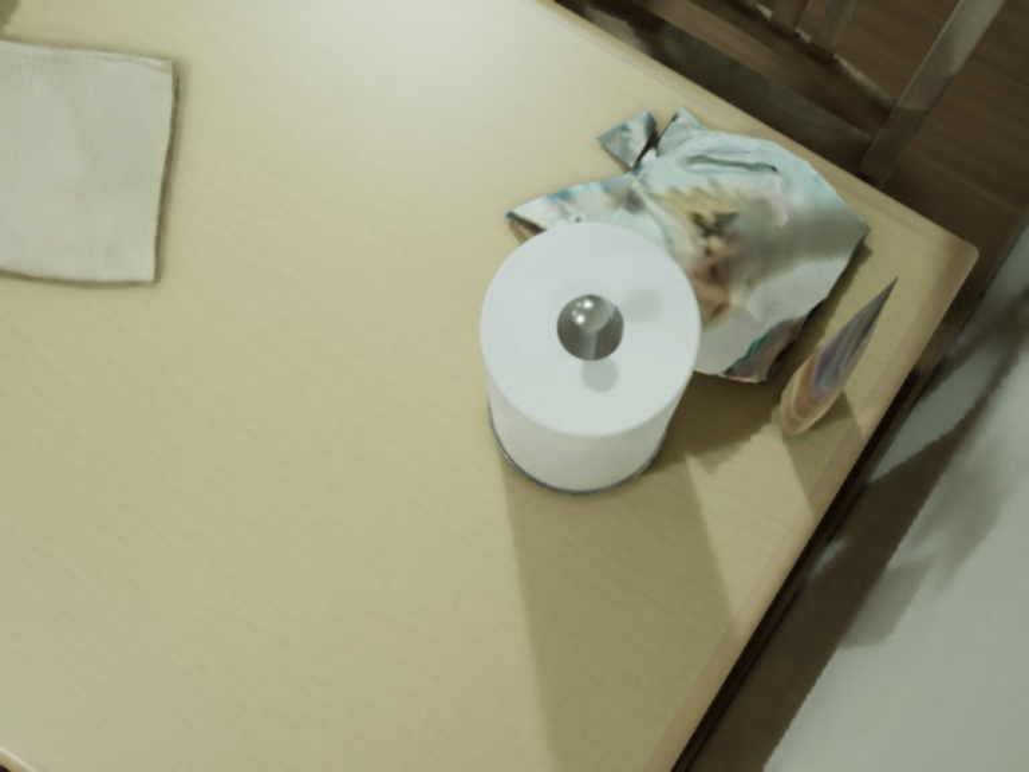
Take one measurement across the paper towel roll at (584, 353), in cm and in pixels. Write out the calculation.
Physical size: about 13.8 cm
Opposite edges: (482, 303), (679, 401)
Apparent size = sqrt((679 - 482)^2 + (401 - 303)^2) = 220 px
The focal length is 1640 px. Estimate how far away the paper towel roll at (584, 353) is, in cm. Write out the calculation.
Depth = focal length * physical size / apparent size = 1640 * 13.8 / 220 = 102.9 cm
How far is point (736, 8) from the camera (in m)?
1.604
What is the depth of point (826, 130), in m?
1.682
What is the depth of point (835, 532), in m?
1.951
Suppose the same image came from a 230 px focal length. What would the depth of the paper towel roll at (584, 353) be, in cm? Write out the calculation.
Depth = focal length * physical size / apparent size = 230 * 13.8 / 220 = 14.4 cm
